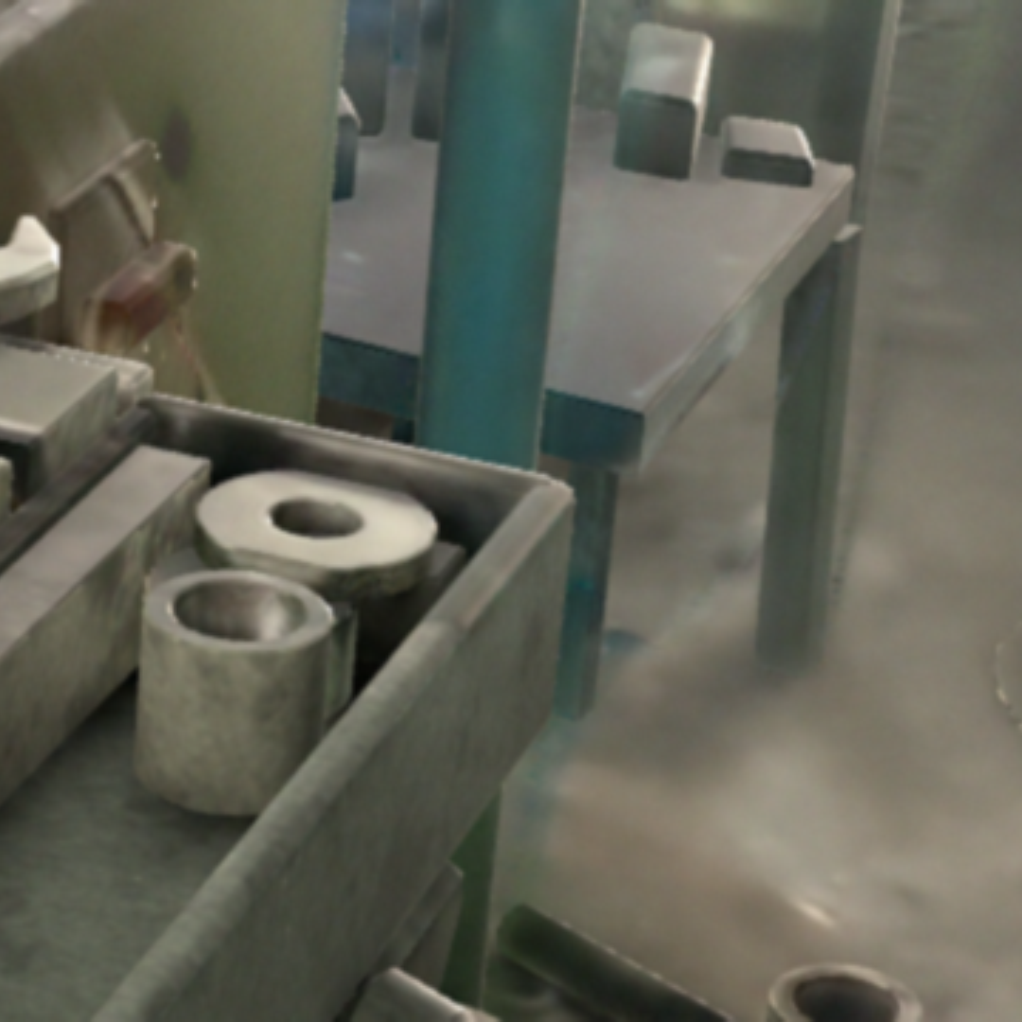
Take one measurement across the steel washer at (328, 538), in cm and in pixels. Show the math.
True span ≈ 4.6 cm
Edges: (196, 510), (434, 561)
Span in the image = sqrt((434 - 196)^2 + (561 - 510)^2) = 243 px
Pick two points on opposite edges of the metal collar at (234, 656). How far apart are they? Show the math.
True span ≈ 4.6 cm
Edges: (225, 814), (240, 570)
Span in the image = sqrt((240 - 225)^2 + (814 - 570)^2) = 244 px
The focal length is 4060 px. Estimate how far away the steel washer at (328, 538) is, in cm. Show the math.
Depth = focal length * true span / span in the image = 4060 * 4.6 / 243 = 76.9 cm
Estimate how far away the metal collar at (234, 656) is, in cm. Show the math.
Depth = focal length * true span / span in the image = 4060 * 4.6 / 244 = 76.5 cm
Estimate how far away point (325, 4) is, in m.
1.39
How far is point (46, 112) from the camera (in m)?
1.16
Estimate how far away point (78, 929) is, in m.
0.68
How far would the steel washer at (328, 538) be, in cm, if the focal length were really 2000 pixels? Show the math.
Depth = focal length * true span / span in the image = 2000 * 4.6 / 243 = 37.9 cm
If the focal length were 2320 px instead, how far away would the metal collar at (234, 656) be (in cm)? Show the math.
Depth = focal length * true span / span in the image = 2320 * 4.6 / 244 = 43.7 cm
